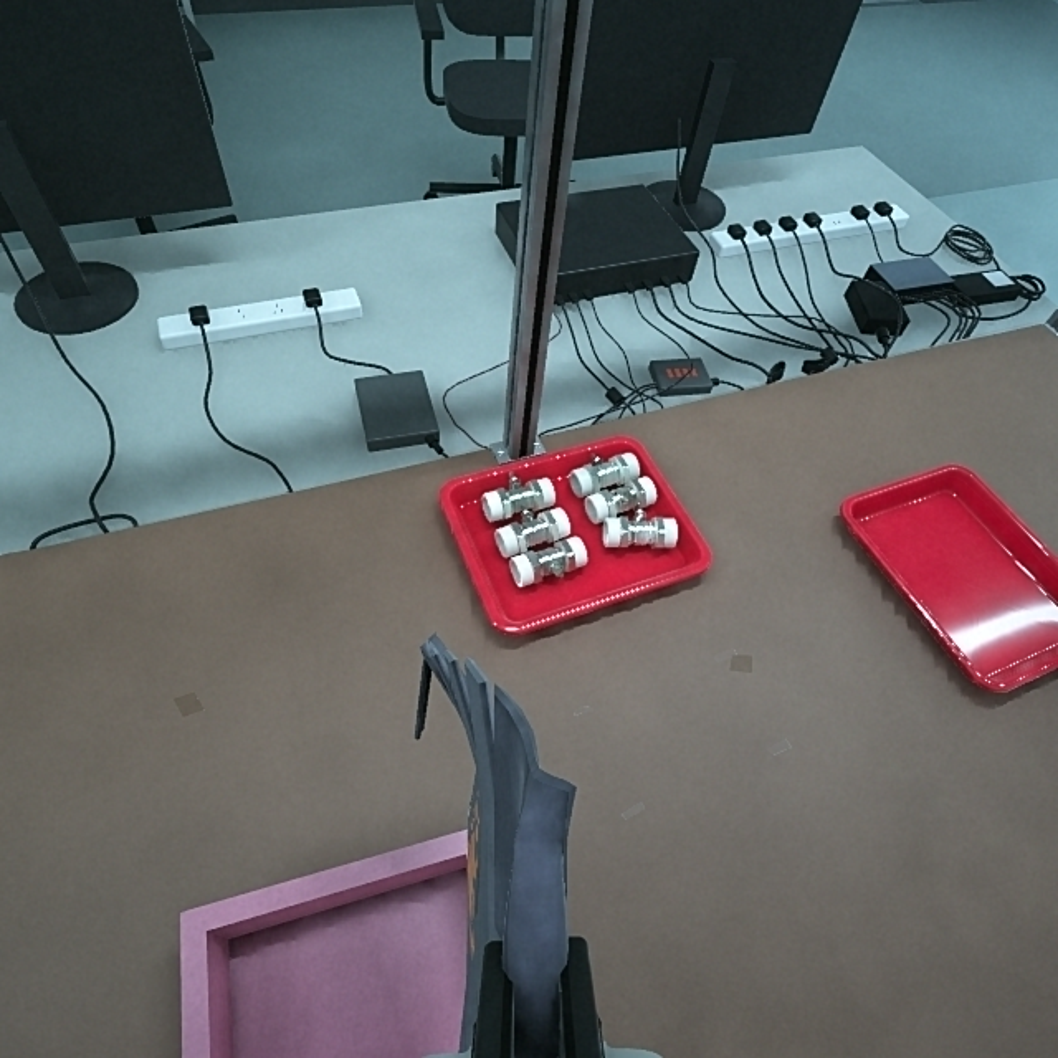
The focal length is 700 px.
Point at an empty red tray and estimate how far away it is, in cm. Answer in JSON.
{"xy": [949, 516], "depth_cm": 109.9}
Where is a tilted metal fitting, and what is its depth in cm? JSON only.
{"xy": [655, 533], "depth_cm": 99.1}
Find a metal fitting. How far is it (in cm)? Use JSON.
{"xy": [635, 495], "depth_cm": 102.7}
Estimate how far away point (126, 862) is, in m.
0.73
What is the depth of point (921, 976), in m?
0.73
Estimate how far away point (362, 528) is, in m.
1.00
